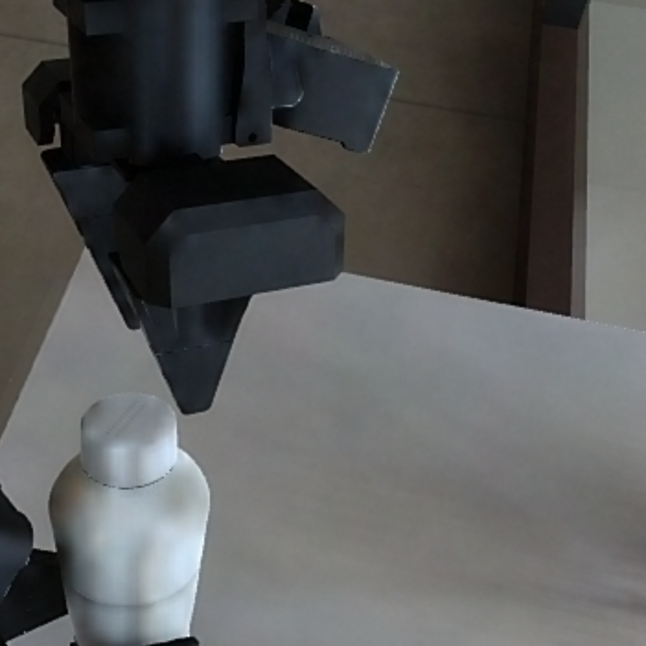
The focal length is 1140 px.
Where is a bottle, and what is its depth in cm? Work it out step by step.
Pixel: (115, 578)
Endpoints: (57, 556), (202, 548)
Span in the image = √((202 - 57)² + (556 - 548)²) = 145 px
Actual span ≈ 5.9 cm
Distance from the camera = focal length × actual span / span in the image = 1140 × 5.9 / 145 = 46.4 cm
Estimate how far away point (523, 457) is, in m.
0.696
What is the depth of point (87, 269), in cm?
78.4
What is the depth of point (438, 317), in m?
0.768
